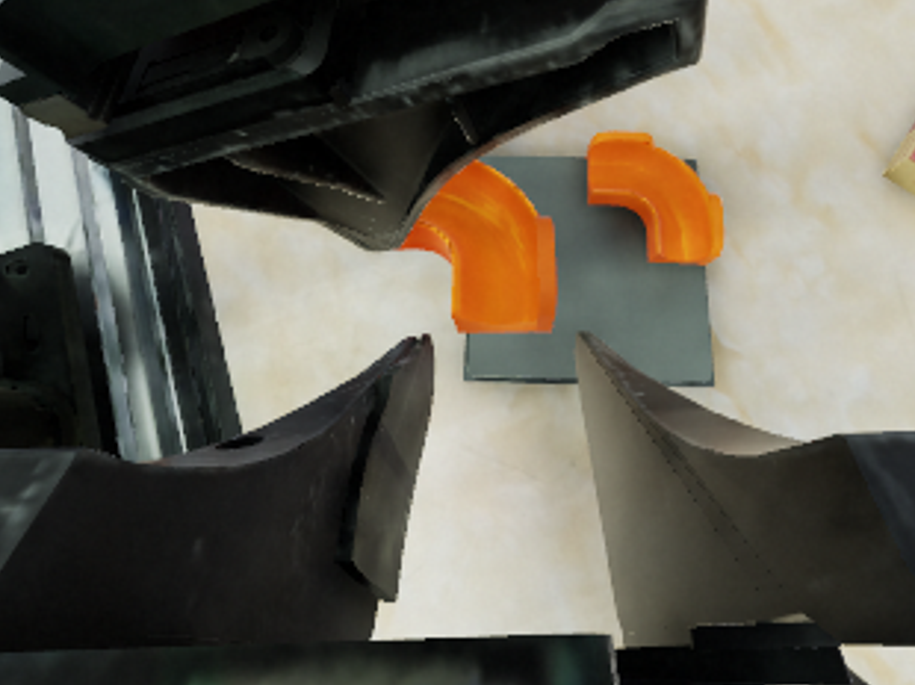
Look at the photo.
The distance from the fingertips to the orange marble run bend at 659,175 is 15.3 cm.
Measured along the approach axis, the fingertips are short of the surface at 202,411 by 3.3 cm.
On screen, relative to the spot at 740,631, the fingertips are higher.
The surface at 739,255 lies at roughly 25.6 cm from the camera.
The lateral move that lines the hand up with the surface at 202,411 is 16.9 cm left.
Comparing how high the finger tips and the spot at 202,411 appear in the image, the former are higher.
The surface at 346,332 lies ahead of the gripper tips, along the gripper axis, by 6.2 cm.
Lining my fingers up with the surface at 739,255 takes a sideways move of 13.3 cm right.
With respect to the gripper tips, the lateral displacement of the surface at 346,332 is 8.7 cm left.
